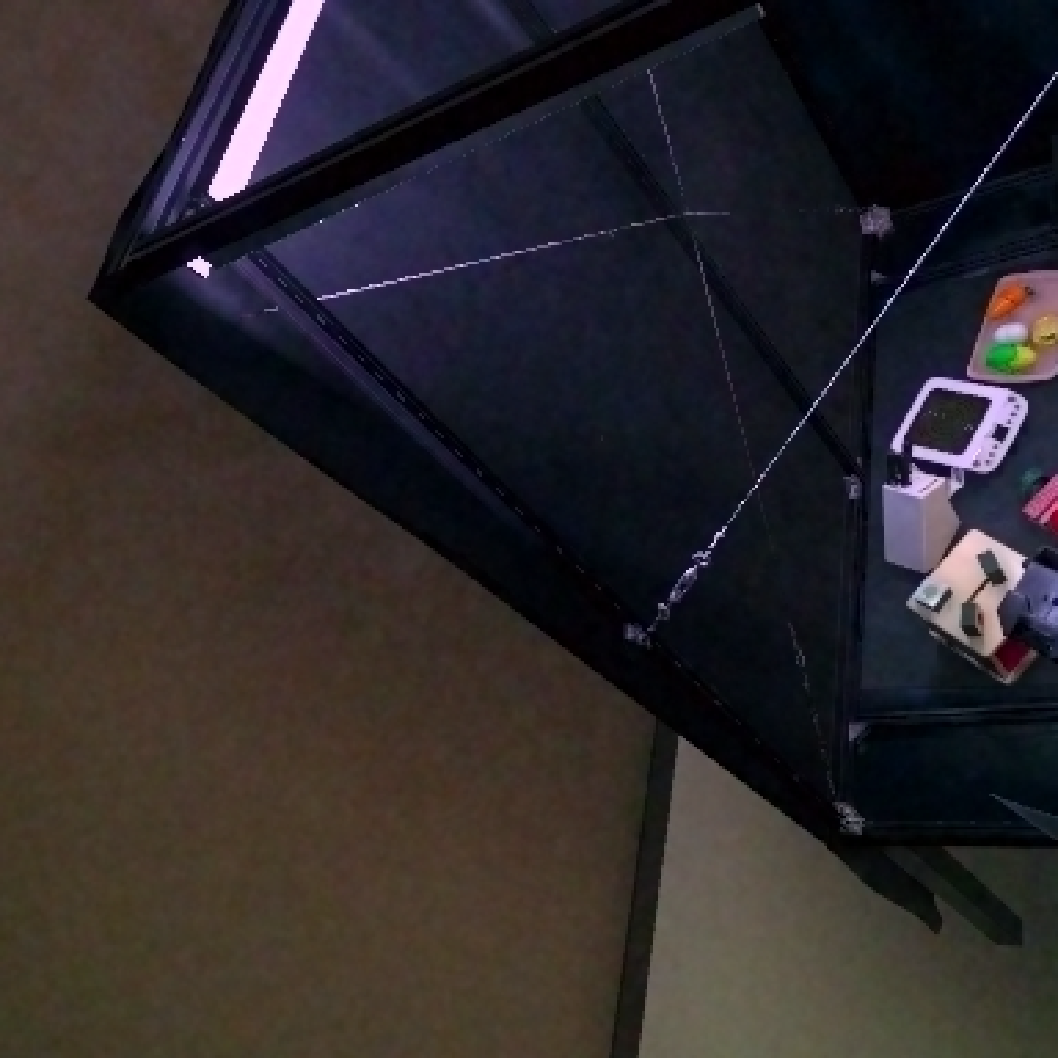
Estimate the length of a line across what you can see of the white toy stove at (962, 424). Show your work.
Actual span ≈ 18.1 cm
Edge pixels: (909, 412), (1016, 437)
Apparent span = sqrt((1016 - 909)^2 + (437 - 412)^2) = 110 px
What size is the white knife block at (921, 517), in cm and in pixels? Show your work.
Actual span ≈ 15.7 cm
Edge pixels: (920, 471), (924, 572)
Apparent span = sqrt((924 - 920)^2 + (572 - 471)^2) = 101 px
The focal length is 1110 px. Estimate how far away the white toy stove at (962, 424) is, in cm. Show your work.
Distance from the camera = focal length * actual span / apparent span = 1110 * 18.1 / 110 = 182.6 cm
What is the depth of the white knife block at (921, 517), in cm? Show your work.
Distance from the camera = focal length * actual span / apparent span = 1110 * 15.7 / 101 = 172.5 cm
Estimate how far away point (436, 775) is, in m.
2.06
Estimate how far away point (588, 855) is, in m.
2.41
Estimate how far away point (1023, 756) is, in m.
1.53
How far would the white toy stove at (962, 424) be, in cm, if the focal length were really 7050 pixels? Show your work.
Distance from the camera = focal length * actual span / apparent span = 7050 * 18.1 / 110 = 1160.0 cm
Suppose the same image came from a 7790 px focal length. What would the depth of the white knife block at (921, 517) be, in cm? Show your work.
Distance from the camera = focal length * actual span / apparent span = 7790 * 15.7 / 101 = 1210.9 cm
